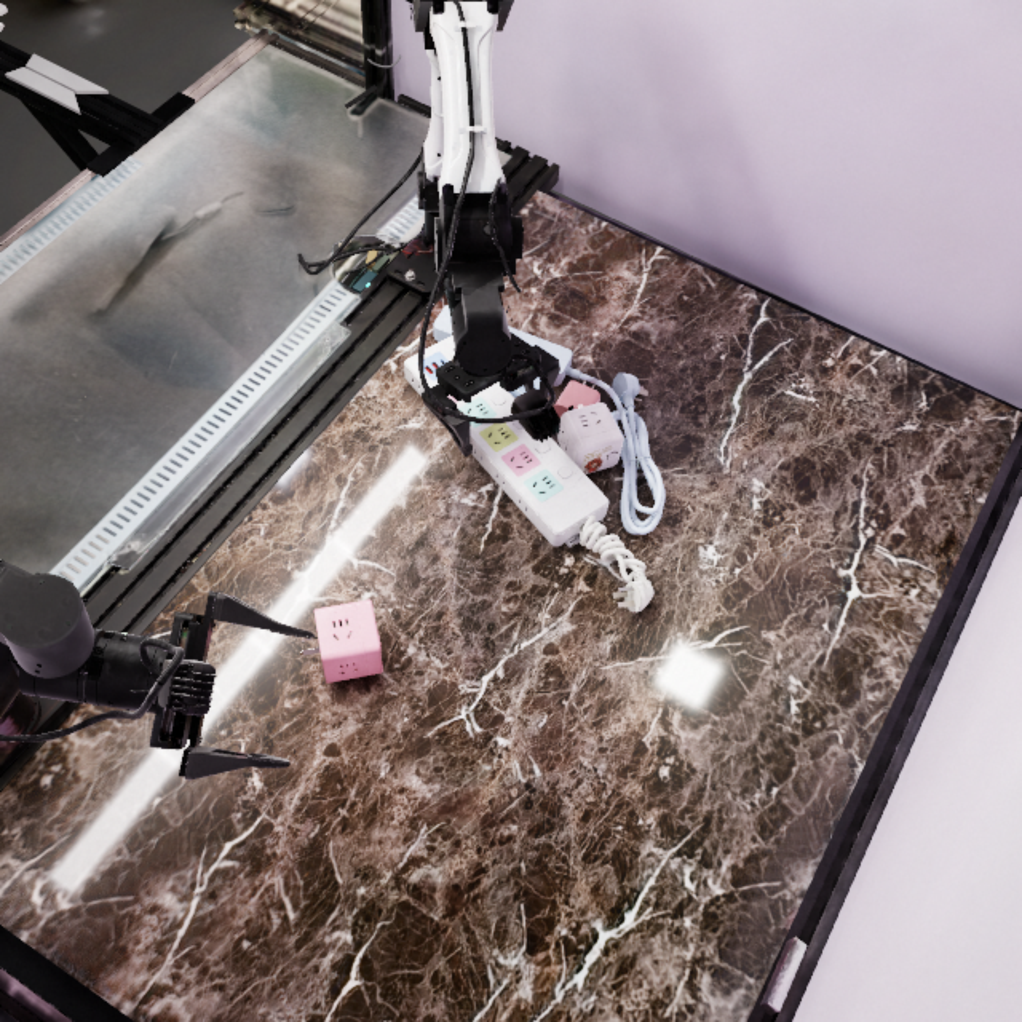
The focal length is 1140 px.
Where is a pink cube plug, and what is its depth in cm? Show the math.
Location: (355, 621)
Endpoints: (333, 606), (346, 679)
Span in the image = √((346 - 333)² + (679 - 606)²) = 74 px
Physical span ≈ 7.8 cm
Depth = focal length × physical span / span in the image = 1140 × 7.8 / 74 = 120.2 cm
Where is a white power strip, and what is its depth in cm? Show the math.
Location: (556, 492)
Endpoints: (539, 531), (592, 484)
Span in the image = √((592 - 539)² + (531 - 484)²) = 71 px
Physical span ≈ 8.0 cm
Depth = focal length × physical span / span in the image = 1140 × 8.0 / 71 = 128.5 cm
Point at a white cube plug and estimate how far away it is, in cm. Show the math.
Location: (599, 436)
Endpoints: (575, 409), (605, 468)
Span in the image = √((605 - 575)² + (468 - 409)²) = 66 px
Physical span ≈ 7.8 cm
Depth = focal length × physical span / span in the image = 1140 × 7.8 / 66 = 134.7 cm
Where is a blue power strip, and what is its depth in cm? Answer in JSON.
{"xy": [629, 388], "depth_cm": 136.0}
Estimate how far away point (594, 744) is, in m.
1.152
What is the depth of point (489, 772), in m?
1.131
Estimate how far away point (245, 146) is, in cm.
159.0
